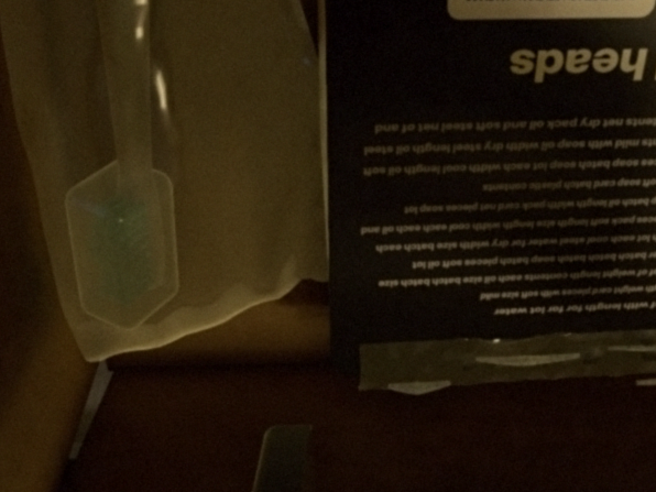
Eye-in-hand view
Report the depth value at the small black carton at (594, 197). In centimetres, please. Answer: about 17.7 centimeters
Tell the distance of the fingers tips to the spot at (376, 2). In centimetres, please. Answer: about 7.9 centimeters
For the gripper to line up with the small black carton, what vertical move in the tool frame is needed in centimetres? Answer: up 3.9 centimeters
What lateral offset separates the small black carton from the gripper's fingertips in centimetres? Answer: right 0.9 centimeters
